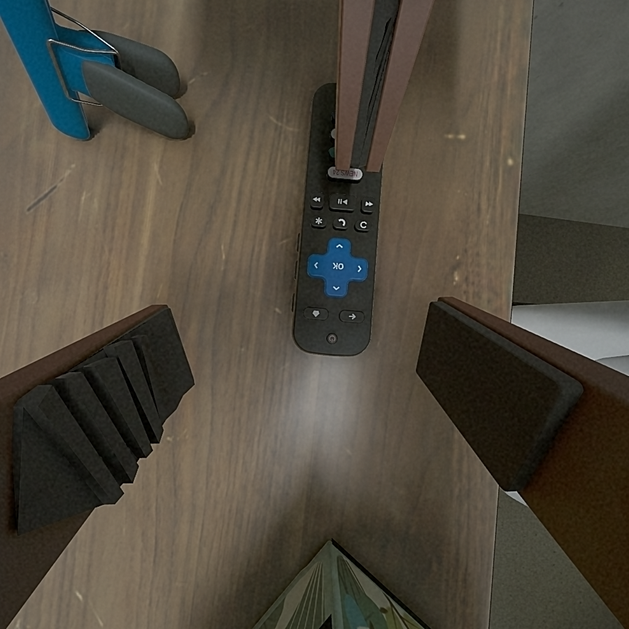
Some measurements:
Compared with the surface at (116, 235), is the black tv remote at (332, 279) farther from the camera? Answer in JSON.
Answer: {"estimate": false}
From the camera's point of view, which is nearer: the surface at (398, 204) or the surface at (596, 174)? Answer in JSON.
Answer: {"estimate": "surface at (398, 204)"}
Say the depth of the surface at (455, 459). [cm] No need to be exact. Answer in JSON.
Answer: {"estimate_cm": 12}
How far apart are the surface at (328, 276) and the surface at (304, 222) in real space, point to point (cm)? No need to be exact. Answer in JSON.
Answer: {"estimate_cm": 3}
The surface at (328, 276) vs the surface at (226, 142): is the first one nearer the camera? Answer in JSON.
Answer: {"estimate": true}
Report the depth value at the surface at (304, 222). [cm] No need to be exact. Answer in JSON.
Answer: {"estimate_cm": 11}
